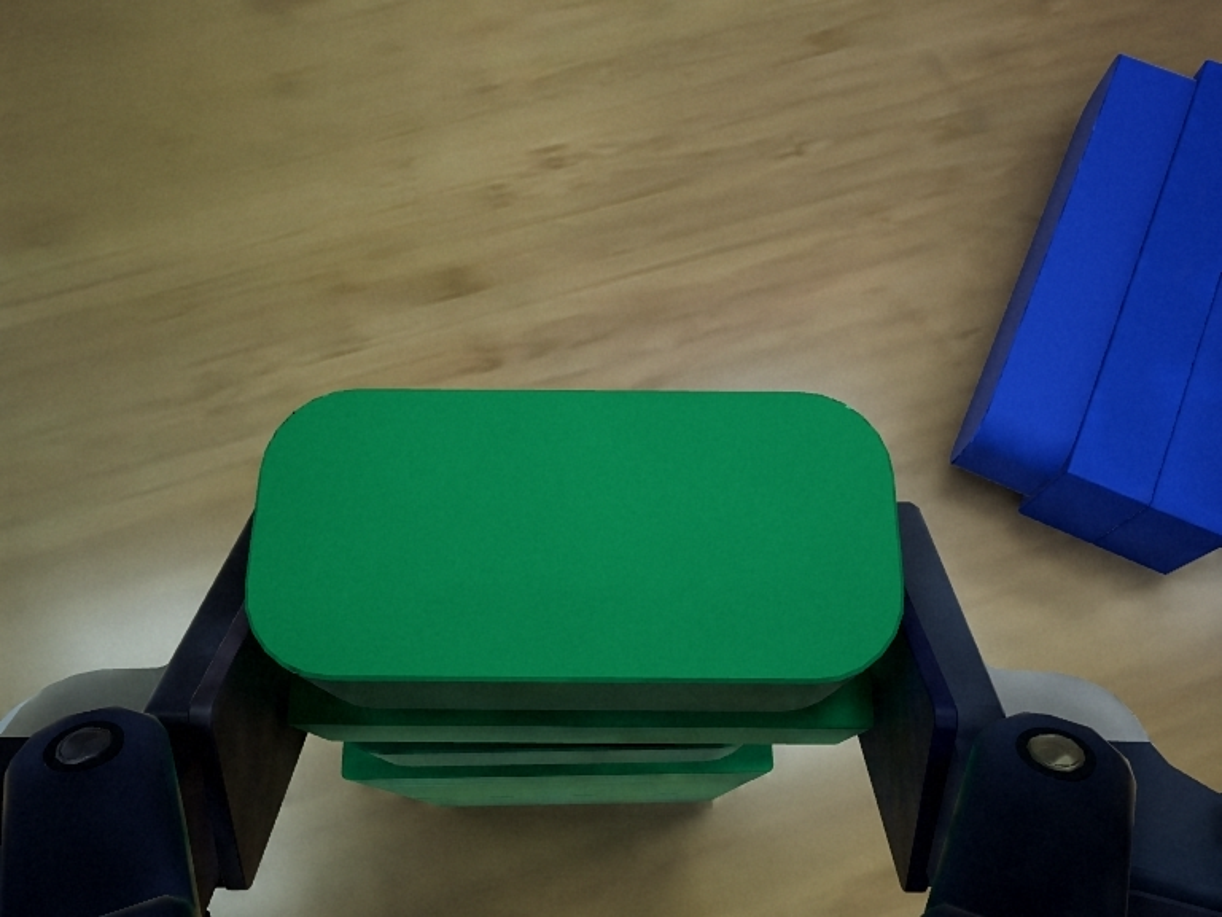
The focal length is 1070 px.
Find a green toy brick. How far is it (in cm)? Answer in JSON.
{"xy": [675, 621], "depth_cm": 9.5}
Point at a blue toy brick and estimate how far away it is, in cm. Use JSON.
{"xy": [1105, 308], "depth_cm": 25.5}
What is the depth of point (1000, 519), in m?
0.268
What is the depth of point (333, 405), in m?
0.102
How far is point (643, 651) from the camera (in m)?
0.094
